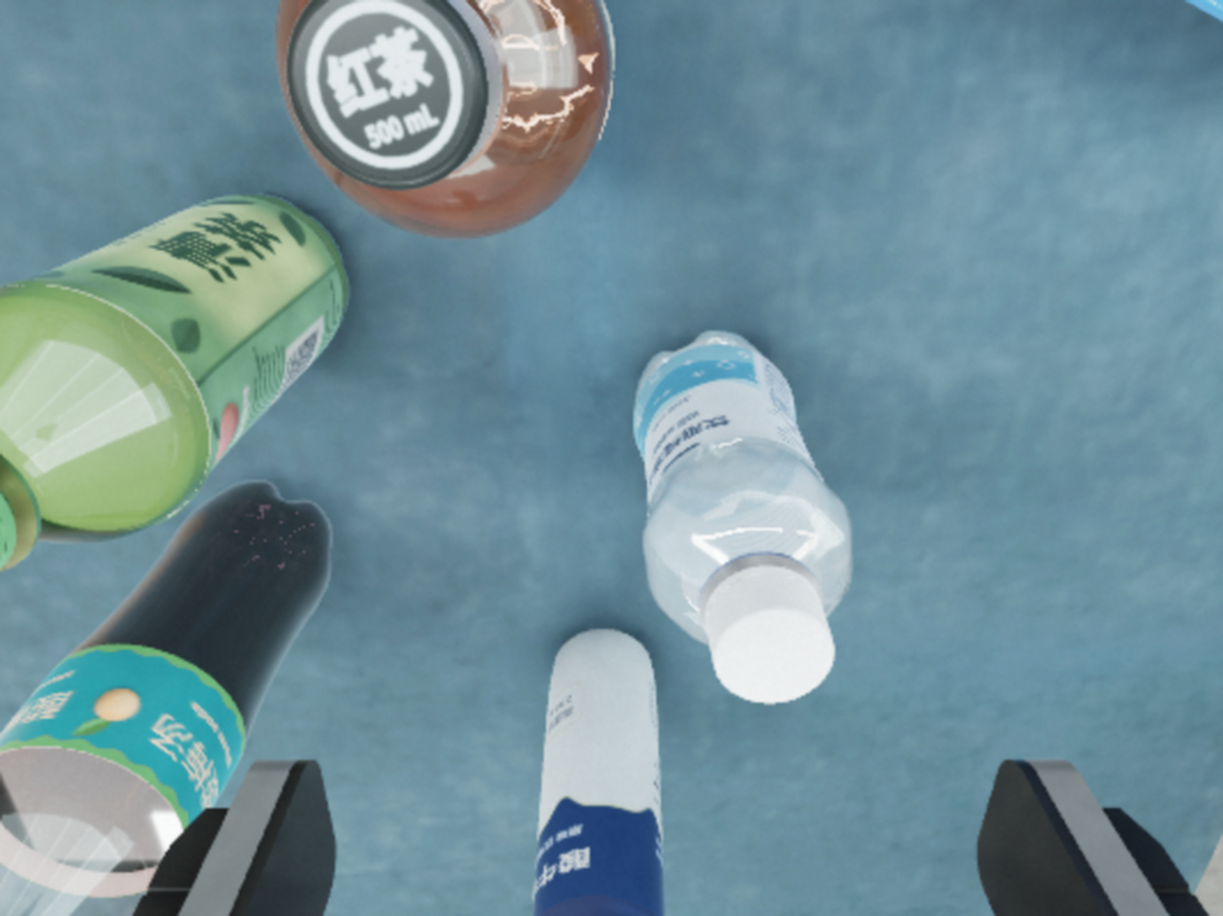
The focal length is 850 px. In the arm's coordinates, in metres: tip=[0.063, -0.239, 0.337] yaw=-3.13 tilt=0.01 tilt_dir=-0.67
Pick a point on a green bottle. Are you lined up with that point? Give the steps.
Green bottle: at (118, 370)
Going straight down, the gripper lands at: (628, 284)
Error right in the picture ≈ -0.117 m
Error up in the picture ≈ 0.021 m, ignoring height (the point only appears below the landing spot because of the viewpoint)
Picture right, in the arm's axes = (cos(yaw), sin(yaw)) = (cos(-3.13), sin(-3.13)) = (-1.000, -0.012)
Picture up, in the arm's axes = (-sin(yaw), cos(yaw)) = (0.012, -1.000)
Move = error right · picture right + error up · picture up = -0.117 · (-1.000, -0.012) + 0.021 · (0.012, -1.000) = (0.117, -0.020) m
Goal = tip + move = (0.063, -0.239) + (0.117, -0.020) = (0.180, -0.259) m
Distance to move = √(0.117² + (-0.020)²) = 0.119 m
Lined up (within 0.02 m)? 0.119 ≥ 0.02, so no
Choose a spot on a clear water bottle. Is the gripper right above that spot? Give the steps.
Clear water bottle: at (753, 508)
Going straight down, the gripper lands at: (628, 284)
Error right in the picture ≈ 0.031 m
Error up in the picture ≈ -0.023 m
Picture right, in the arm's axes = (cos(yaw), sin(yaw)) = (cos(-3.13), sin(-3.13)) = (-1.000, -0.012)
Picture up, in the arm's axes = (-sin(yaw), cos(yaw)) = (0.012, -1.000)
Move = error right · picture right + error up · picture up = 0.031 · (-1.000, -0.012) + (-0.023) · (0.012, -1.000) = (-0.031, 0.023) m
Goal = tip + move = (0.063, -0.239) + (-0.031, 0.023) = (0.032, -0.216) m
Distance to move = √((-0.031)² + 0.023²) = 0.039 m
Lined up (within 0.02 m)? 0.039 ≥ 0.02, so no
